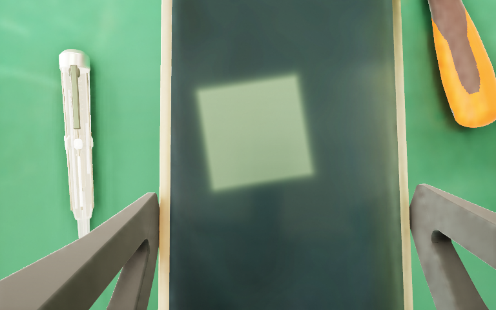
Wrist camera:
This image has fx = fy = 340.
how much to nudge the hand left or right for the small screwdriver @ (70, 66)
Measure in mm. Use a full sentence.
The lateral shift required before the jaws line up with the small screwdriver @ (70, 66) is 108 mm to the left.
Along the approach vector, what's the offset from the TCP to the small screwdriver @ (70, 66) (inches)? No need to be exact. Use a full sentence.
Depth-wise, along the approach, the small screwdriver @ (70, 66) lies in front of the fingers by 4 in.
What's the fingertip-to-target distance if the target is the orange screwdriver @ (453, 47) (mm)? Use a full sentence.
From the fingertips, the distance to the orange screwdriver @ (453, 47) comes to 140 mm.
